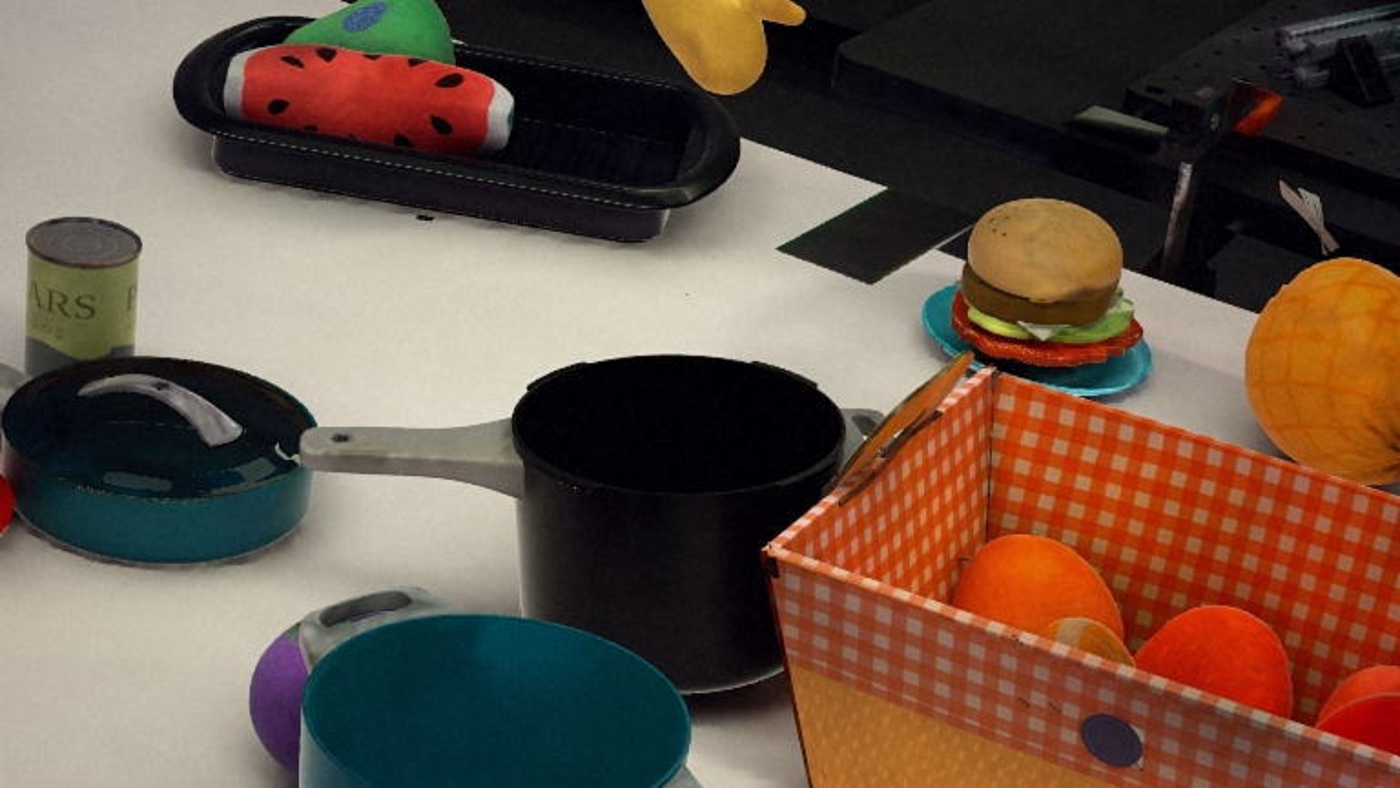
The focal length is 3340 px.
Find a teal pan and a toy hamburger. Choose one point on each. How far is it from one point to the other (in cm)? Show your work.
Teal pan: pixel (181, 522), depth ≈ 116.3 cm
Toy hamburger: pixel (1032, 292), depth ≈ 138.3 cm
Offset across the image ≈ 33.0 cm
Depth offset = 138.3 − 116.3 = 22.0 cm
Total distance = √(offset across the image² + depth offset²) = √(33.0² + 22.0²) = 39.7 cm
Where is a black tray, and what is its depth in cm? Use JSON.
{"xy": [542, 161], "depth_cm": 154.9}
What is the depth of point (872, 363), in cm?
140.4
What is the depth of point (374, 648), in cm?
99.8
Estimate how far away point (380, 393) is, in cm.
131.9
